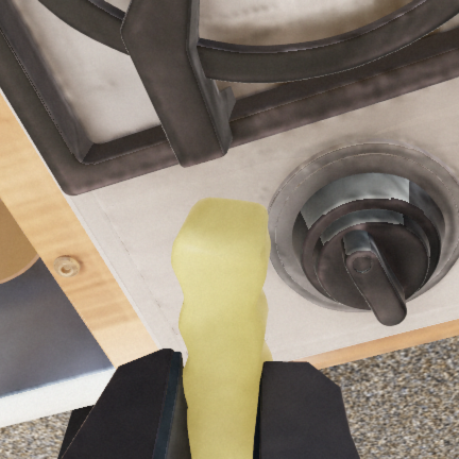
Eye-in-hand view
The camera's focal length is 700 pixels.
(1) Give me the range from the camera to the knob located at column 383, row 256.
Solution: Its depth is about 15.5 centimeters.
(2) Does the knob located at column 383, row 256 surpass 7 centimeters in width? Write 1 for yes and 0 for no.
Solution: 0
